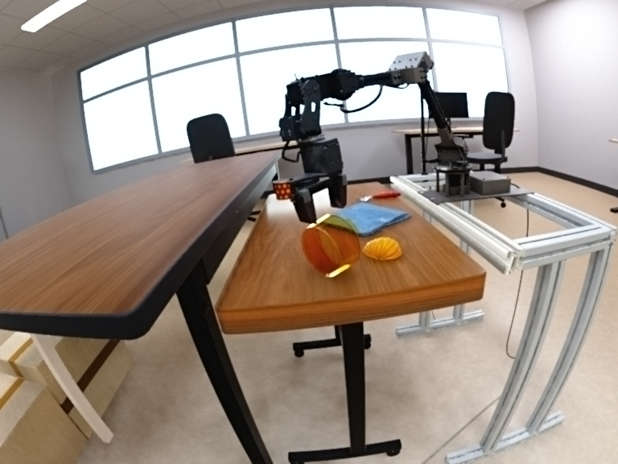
Between the transparent cup at x=327, y=247 and the point at x=430, y=420, the distance is 75.8 cm.
The estimated depth of the point at x=550, y=368 from the camera is 81.0 cm.
Looking through the camera, the point at x=467, y=306 is about 129.9 cm away.
Looking at the transparent cup at x=327, y=247 and the point at x=335, y=360, the one further back is the point at x=335, y=360.
